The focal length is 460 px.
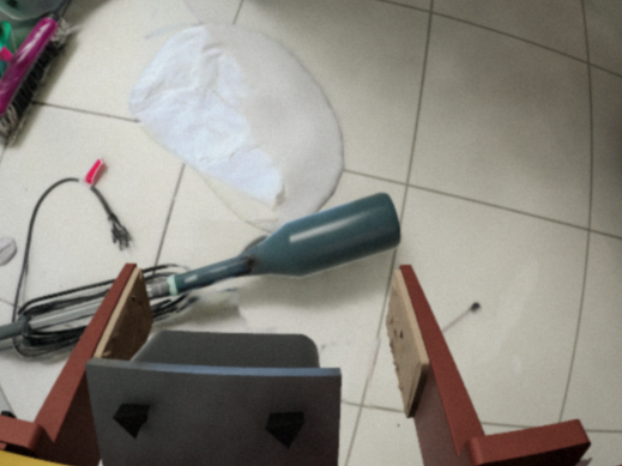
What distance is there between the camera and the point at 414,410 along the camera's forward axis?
112 mm

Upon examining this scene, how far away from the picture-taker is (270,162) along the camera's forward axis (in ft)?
2.667

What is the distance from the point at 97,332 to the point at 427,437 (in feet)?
0.279

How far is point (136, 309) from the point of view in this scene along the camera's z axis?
126 mm

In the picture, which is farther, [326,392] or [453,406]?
[453,406]

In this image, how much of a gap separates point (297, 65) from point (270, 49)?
6.6 centimetres

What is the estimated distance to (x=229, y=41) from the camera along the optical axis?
2.878ft

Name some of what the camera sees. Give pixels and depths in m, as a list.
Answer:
- purple broom (17, 86): 0.790 m
- white floor cloth (233, 90): 0.837 m
- dark teal vacuum (364, 240): 0.714 m

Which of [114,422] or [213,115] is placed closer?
[114,422]

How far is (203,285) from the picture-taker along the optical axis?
2.427 feet

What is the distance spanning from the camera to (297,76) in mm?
864

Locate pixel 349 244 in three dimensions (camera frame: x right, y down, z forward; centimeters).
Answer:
(5.9, 1.9, 71.3)

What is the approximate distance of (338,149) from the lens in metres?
0.850

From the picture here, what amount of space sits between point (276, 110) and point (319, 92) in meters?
0.096

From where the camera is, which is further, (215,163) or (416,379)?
(215,163)

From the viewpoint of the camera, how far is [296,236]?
0.712 meters

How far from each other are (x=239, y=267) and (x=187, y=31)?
0.525 metres

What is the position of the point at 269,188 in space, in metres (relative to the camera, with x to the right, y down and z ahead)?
(-0.075, -0.079, 0.814)
